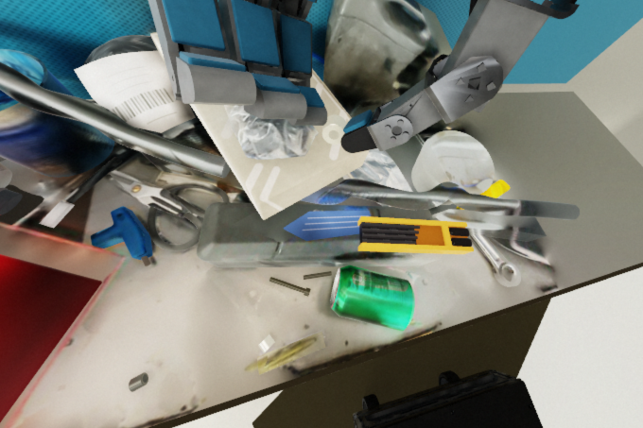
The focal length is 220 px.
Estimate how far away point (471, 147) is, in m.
0.414
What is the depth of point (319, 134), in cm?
23.3
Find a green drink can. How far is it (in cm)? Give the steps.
Position in the image: (390, 312)
Opposite edges: (333, 287), (413, 308)
Span in the image = sqrt((413 - 333)**2 + (308 - 287)**2) = 83 px
True span ~ 10.8 cm
Depth = focal length * true span / span in the image = 220 * 10.8 / 83 = 28.6 cm
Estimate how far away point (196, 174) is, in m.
0.354
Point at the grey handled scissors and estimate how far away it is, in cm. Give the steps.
Position in the image: (163, 201)
Opposite edges: (161, 248), (169, 183)
Span in the image = sqrt((169 - 161)**2 + (248 - 183)**2) = 65 px
True span ~ 9.8 cm
Depth = focal length * true span / span in the image = 220 * 9.8 / 65 = 33.2 cm
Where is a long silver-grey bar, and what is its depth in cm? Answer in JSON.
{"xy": [48, 97], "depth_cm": 22.9}
